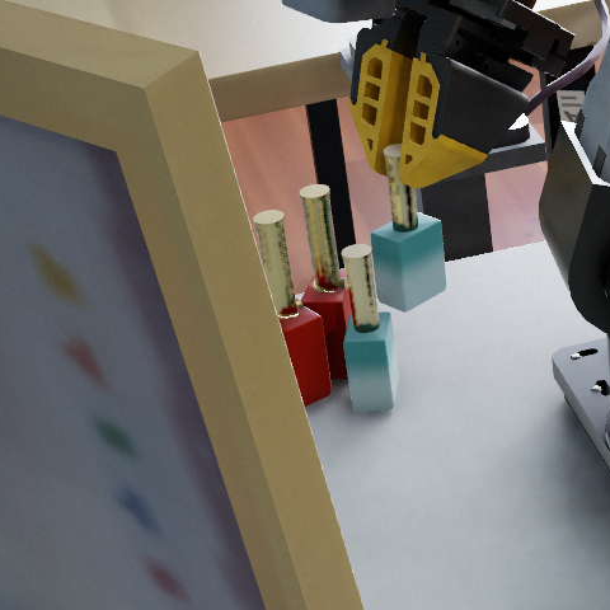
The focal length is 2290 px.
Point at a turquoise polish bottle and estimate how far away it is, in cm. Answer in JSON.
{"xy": [400, 268], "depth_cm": 112.1}
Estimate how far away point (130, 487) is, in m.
0.637
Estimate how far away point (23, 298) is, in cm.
61.8
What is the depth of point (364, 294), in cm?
110.3
